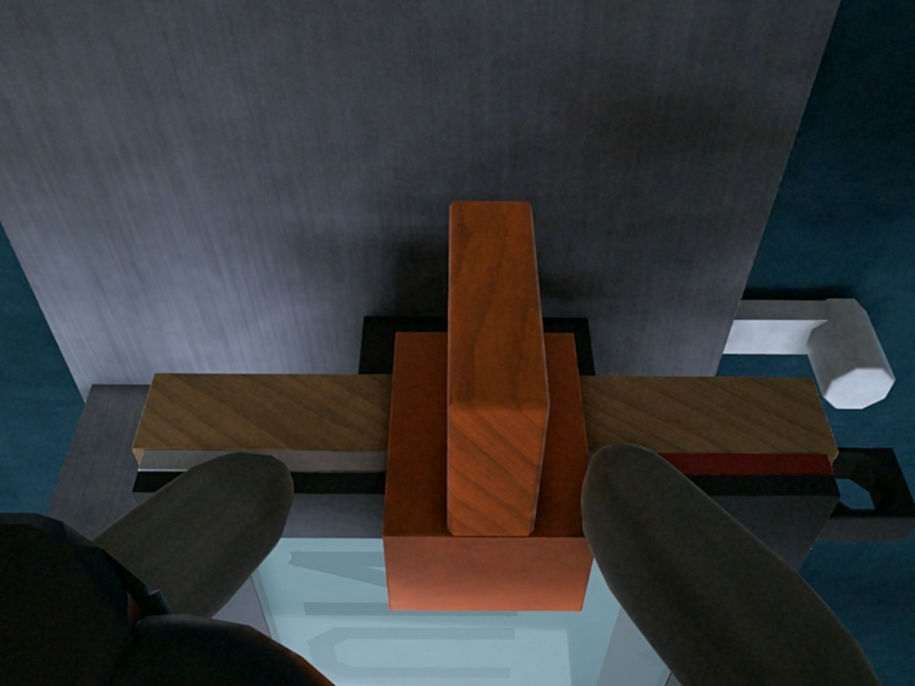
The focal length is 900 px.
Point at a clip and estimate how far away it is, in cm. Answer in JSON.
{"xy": [500, 482], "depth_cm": 11.5}
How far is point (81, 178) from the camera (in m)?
0.180
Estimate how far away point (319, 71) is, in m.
0.163
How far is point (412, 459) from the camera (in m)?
0.133
